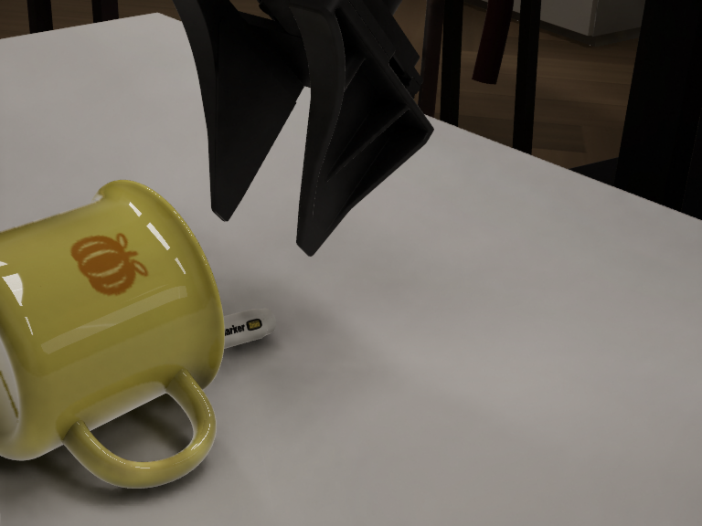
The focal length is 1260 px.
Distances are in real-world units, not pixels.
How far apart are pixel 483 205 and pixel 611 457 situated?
26.6 cm

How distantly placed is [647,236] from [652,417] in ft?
0.661

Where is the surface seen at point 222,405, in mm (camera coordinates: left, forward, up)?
(56, 551, -62)

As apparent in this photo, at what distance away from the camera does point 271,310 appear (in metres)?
0.633

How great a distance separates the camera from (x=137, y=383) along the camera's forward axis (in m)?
0.495

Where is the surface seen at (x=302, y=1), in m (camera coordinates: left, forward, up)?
(0.019, 0.503, 0.104)

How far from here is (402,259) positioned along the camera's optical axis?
0.695 metres

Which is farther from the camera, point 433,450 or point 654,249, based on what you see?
point 654,249

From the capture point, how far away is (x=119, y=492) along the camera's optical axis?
1.612 feet

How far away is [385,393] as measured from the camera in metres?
0.569

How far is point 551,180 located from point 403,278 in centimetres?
18.4

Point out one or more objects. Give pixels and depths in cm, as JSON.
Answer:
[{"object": "whiteboard marker", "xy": [245, 327], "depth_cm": 58.8}, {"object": "yellow mug", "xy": [123, 305], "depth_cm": 48.2}]

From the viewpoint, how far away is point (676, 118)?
109.1cm

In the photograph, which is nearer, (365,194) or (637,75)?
(365,194)

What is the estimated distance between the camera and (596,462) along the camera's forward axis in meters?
0.530

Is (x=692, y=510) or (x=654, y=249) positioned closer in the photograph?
(x=692, y=510)

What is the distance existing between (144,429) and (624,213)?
365 millimetres

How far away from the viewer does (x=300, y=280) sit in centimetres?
66.4
